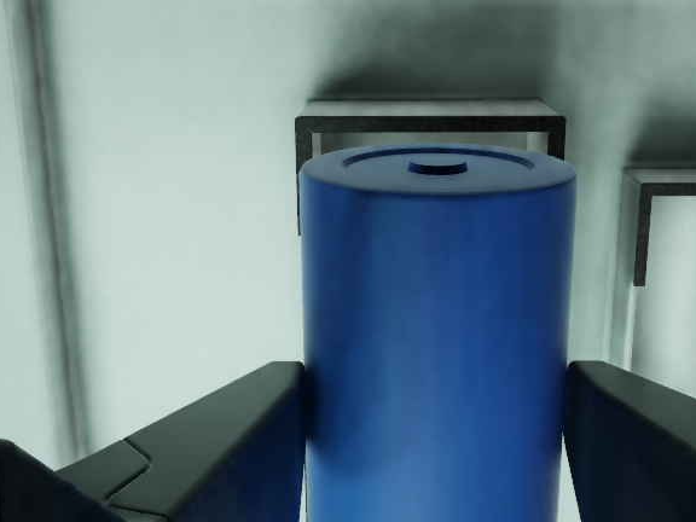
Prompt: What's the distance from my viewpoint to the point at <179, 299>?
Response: ~0.164 metres

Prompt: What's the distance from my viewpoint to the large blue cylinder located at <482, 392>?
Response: ~0.100 metres

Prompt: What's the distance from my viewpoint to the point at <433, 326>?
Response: ~0.098 metres

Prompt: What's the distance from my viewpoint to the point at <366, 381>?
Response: ~0.102 metres

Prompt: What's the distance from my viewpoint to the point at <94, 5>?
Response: ~0.151 metres

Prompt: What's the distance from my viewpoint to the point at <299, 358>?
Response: ~0.166 metres

